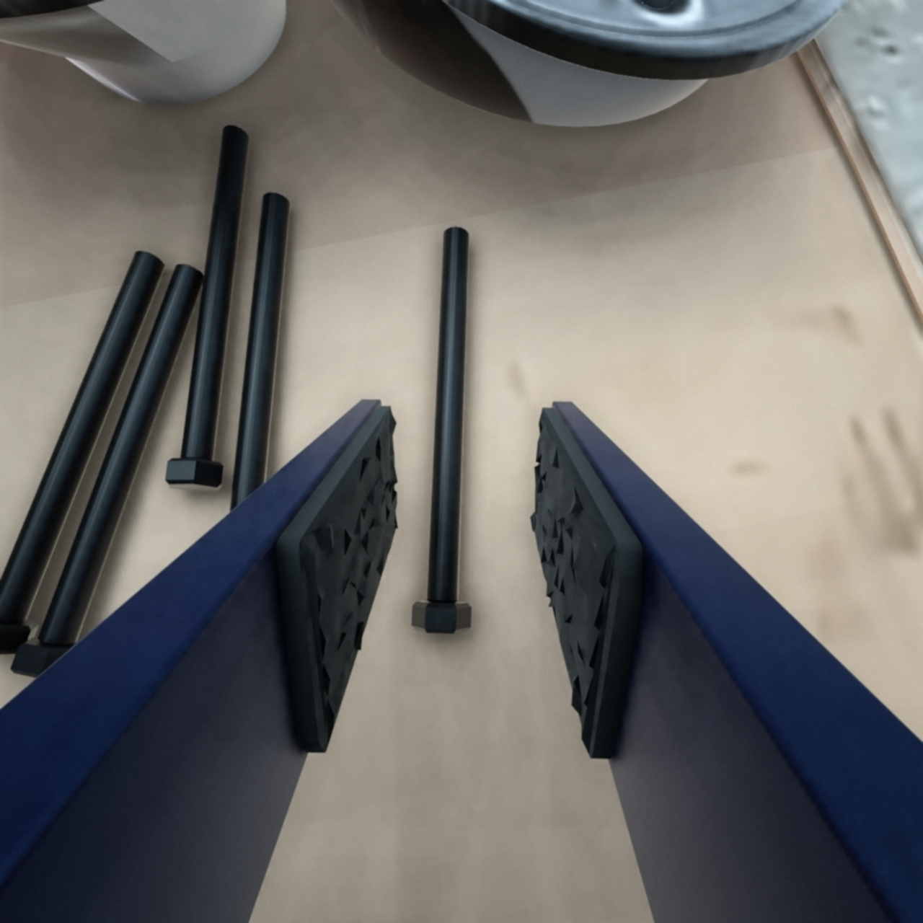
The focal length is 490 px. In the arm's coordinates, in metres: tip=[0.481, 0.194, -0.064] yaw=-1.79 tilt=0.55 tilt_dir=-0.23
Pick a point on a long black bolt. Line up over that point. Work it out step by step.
Long black bolt: at (451, 386)
Where the gripper would land: (466, 488)
Offset right in the picture ≈ -0.003 m
Offset up in the picture ≈ 0.023 m
Picture right, in the arm's axes = (cos(yaw), sin(yaw)) = (cos(-1.79), sin(-1.79)) = (-0.217, -0.976)
Picture up, in the arm's axes = (-sin(yaw), cos(yaw)) = (0.976, -0.217)
Move = offset right * picture right + offset up * picture up = -0.003 * (-0.217, -0.976) + 0.023 * (0.976, -0.217) = (0.023, -0.002) m
New position = tip + move = (0.481, 0.194) + (0.023, -0.002) = (0.504, 0.192) m
Distance to move = sqrt(0.023^2 + (-0.002)^2) = 0.023 m
Lined up to begin with (within 0.02 m)? 0.023 >= 0.02, so no
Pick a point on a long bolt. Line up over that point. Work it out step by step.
Long bolt: at (254, 395)
Where the gripper would land: (466, 488)
Offset right in the picture ≈ -0.050 m
Offset up in the picture ≈ 0.021 m
Picture right, in the arm's axes = (cos(yaw), sin(yaw)) = (cos(-1.79), sin(-1.79)) = (-0.217, -0.976)
Picture up, in the arm's axes = (-sin(yaw), cos(yaw)) = (0.976, -0.217)
Move = offset right * picture right + offset up * picture up = -0.050 * (-0.217, -0.976) + 0.021 * (0.976, -0.217) = (0.031, 0.044) m
New position = tip + move = (0.481, 0.194) + (0.031, 0.044) = (0.512, 0.238) m
Distance to move = sqrt(0.031^2 + 0.044^2) = 0.054 m
Lined up to begin with (within 0.02 m)? 0.054 >= 0.02, so no
